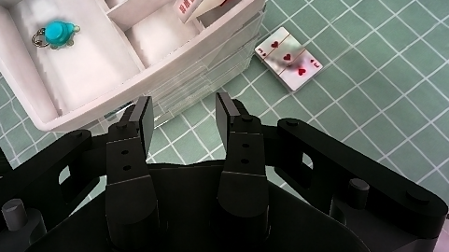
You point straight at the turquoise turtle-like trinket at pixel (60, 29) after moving 10.8 centimeters to the left and 4.0 centimeters up.
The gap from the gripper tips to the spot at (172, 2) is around 11.8 centimeters.
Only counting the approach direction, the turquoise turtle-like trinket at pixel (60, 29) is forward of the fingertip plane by 9.2 centimeters.
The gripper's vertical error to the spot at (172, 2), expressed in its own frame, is 6.3 centimeters up.
